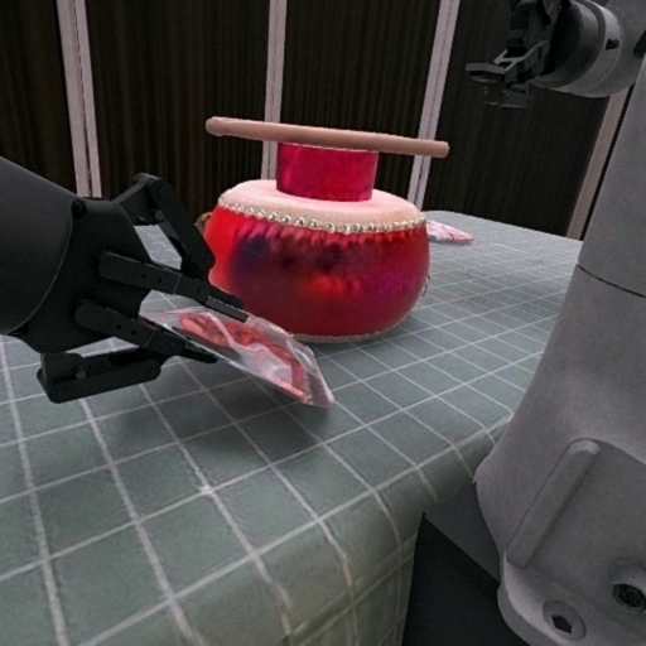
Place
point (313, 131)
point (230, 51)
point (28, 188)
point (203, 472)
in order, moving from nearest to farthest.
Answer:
point (28, 188), point (203, 472), point (313, 131), point (230, 51)

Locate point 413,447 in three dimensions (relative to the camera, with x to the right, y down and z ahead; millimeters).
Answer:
(61, 84, 300)

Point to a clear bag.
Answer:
(265, 352)

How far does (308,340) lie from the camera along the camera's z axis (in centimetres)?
42.5

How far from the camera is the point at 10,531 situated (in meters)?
0.212

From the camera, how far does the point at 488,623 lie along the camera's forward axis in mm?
230

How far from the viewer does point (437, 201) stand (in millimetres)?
1626

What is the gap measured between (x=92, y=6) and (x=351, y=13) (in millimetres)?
709

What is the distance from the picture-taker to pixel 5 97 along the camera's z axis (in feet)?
2.936

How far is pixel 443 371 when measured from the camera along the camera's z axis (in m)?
0.404

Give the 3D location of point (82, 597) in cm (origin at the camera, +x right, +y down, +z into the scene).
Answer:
(-10.1, 11.6, 18.7)

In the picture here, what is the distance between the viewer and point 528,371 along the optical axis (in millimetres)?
420

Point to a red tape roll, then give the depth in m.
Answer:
[308,182], 0.417 m

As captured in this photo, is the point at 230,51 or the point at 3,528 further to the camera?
the point at 230,51

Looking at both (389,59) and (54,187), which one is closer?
(54,187)

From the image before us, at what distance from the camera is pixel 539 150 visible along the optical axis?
57.69 inches

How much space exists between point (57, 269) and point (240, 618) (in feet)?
0.558

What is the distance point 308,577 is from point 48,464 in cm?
16.0

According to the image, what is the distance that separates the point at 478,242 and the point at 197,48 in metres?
0.855

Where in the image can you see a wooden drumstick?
[294,131]
